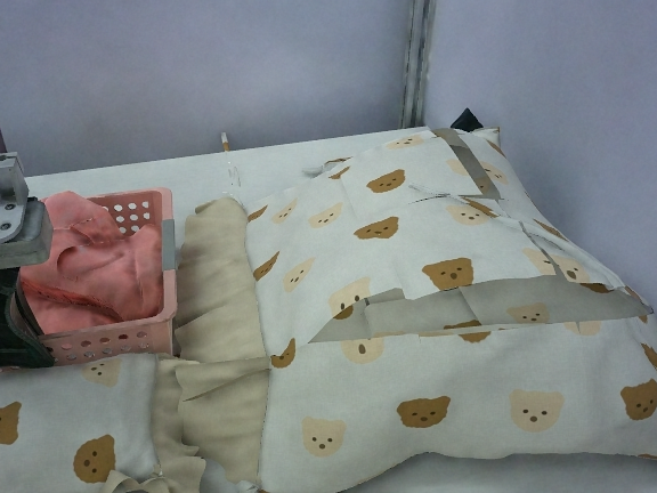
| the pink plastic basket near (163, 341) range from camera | 510 mm. |
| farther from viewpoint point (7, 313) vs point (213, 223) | Point (213, 223). |
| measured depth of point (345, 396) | 430 mm. |
